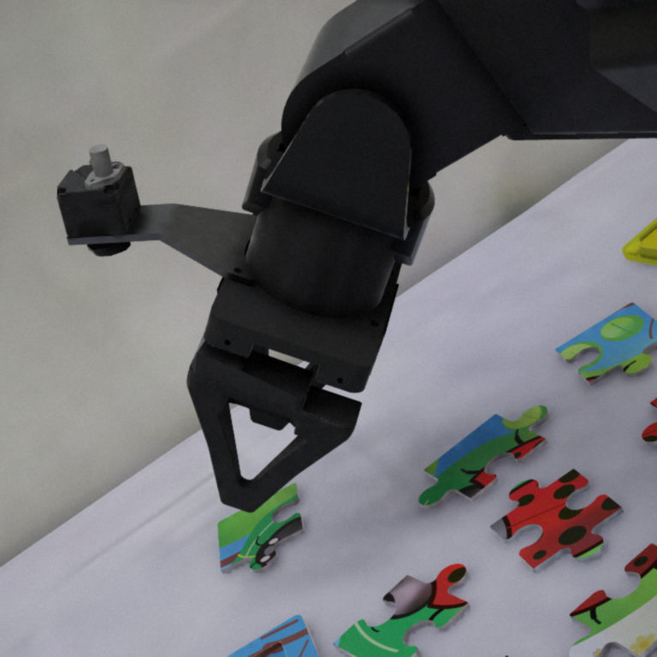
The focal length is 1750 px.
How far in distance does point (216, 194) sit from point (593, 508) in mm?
294

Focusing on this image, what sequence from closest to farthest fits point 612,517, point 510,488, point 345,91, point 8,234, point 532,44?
point 532,44, point 345,91, point 612,517, point 510,488, point 8,234

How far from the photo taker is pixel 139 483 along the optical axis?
2.892ft

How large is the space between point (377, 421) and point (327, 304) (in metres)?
0.15

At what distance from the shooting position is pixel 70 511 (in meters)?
0.89

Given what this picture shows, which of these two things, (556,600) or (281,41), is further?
(281,41)

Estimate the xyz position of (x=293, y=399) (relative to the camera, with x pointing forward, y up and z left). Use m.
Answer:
(0.667, -0.027, 0.013)

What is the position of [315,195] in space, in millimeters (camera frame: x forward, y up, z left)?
(635, 48, 5)

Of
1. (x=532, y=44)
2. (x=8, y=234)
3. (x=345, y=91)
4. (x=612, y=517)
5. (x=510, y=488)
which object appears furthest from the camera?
(x=8, y=234)

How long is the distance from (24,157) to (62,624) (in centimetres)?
22.1

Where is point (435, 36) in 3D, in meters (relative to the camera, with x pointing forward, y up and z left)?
(0.604, 0.101, -0.037)

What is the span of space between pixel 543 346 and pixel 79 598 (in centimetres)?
24.4

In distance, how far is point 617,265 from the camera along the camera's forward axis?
32.46 inches

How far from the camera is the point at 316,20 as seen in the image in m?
0.85

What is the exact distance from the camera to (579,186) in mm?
917

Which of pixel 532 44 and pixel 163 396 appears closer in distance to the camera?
pixel 532 44

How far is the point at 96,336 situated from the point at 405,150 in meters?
0.30

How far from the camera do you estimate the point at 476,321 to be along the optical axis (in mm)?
848

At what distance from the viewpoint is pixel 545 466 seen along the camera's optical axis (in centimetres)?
71.2

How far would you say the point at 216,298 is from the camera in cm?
66.4

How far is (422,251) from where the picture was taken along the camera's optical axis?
0.92 m

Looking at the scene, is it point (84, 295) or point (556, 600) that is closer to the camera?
point (556, 600)

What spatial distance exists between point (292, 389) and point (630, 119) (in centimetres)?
18.9
